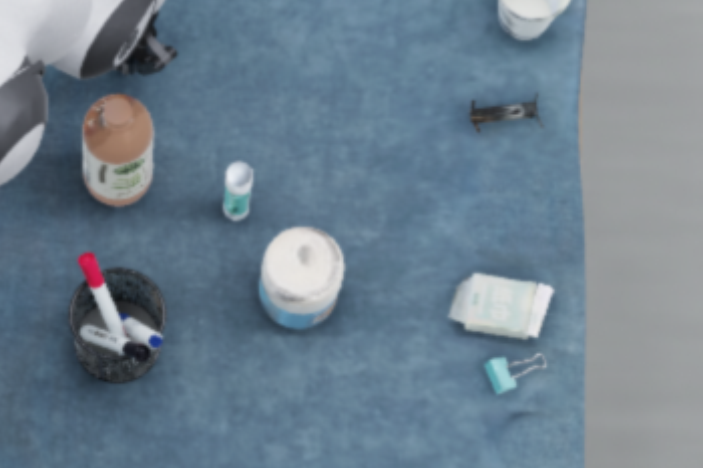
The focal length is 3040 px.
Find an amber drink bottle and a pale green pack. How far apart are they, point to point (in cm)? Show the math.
Amber drink bottle: pixel (115, 119), depth ≈ 277.1 cm
Pale green pack: pixel (513, 308), depth ≈ 289.3 cm
Gap across the image ≈ 41.3 cm
Depth gap = 289.3 - 277.1 = 12.2 cm
Total distance = √(gap across the image² + depth gap²) = √(41.3² + 12.2²) = 43.1 cm
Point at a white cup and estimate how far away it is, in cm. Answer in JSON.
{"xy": [529, 7], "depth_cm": 301.3}
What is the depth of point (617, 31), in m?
3.82
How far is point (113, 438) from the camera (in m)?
2.87
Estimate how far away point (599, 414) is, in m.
3.66
